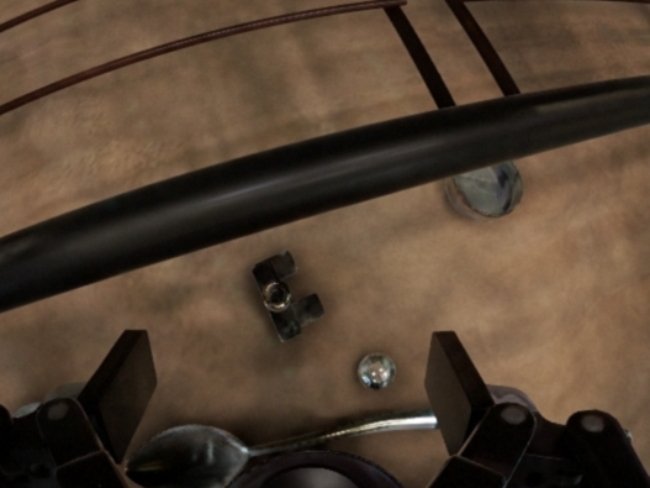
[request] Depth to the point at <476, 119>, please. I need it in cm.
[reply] about 8.0 centimetres
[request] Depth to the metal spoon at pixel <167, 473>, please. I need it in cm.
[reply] about 18.1 centimetres
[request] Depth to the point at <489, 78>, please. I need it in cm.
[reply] about 26.7 centimetres
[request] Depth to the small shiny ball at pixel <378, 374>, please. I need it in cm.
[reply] about 19.9 centimetres
